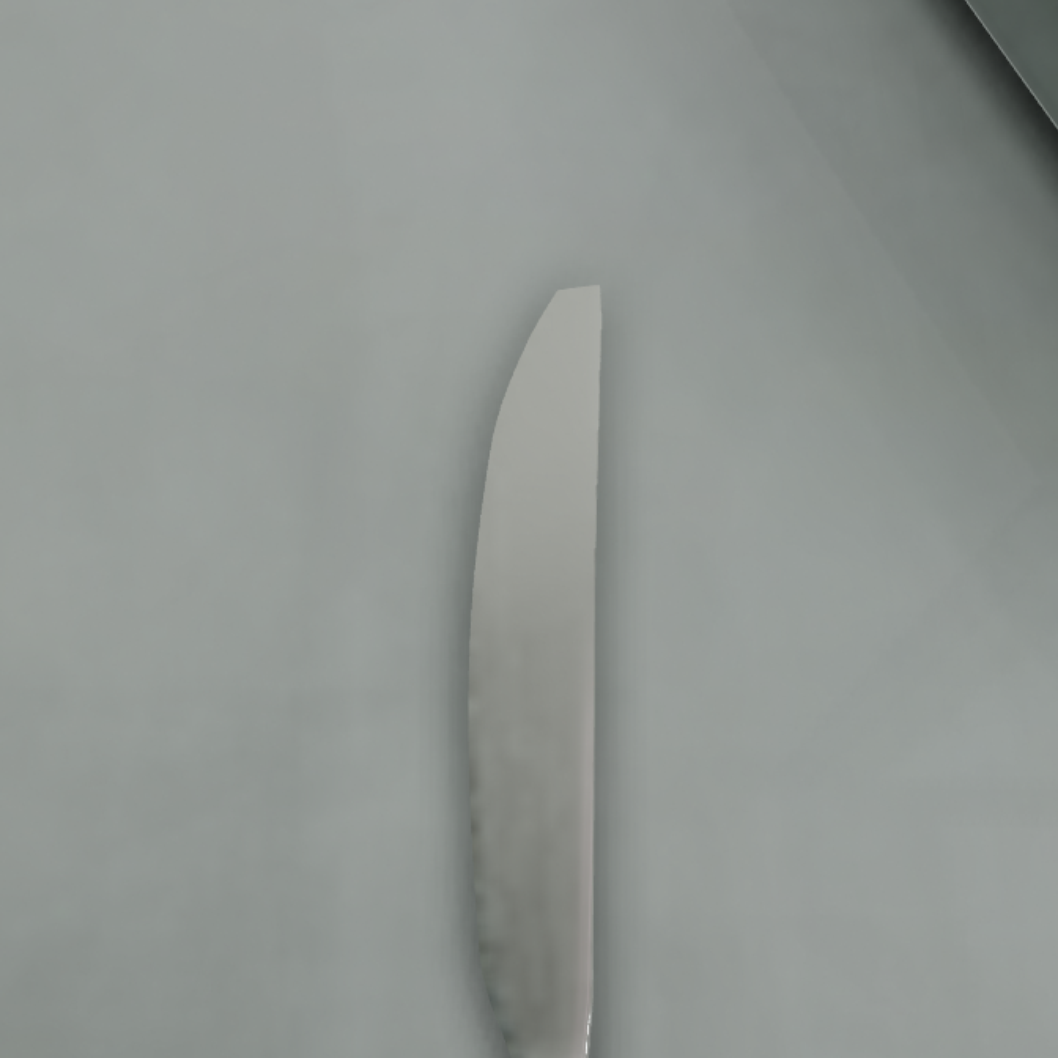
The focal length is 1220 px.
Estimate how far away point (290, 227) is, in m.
0.23
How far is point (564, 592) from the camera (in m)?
0.17
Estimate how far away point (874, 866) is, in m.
0.18
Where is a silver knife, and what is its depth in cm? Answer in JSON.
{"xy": [545, 663], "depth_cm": 16.6}
